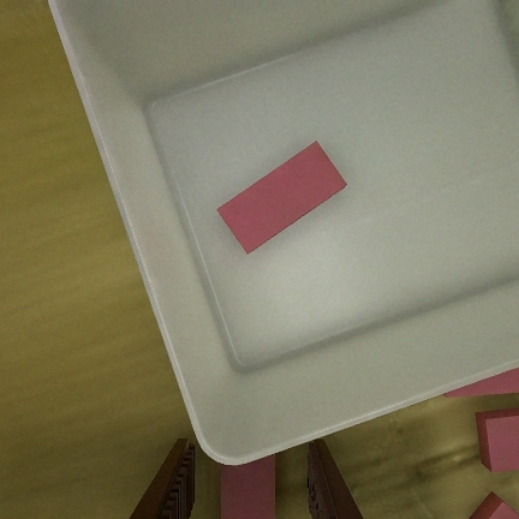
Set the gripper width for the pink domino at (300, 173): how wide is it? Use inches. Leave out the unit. 0.8
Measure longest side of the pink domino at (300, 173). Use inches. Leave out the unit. 1.8
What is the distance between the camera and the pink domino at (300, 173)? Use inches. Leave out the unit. 5.8
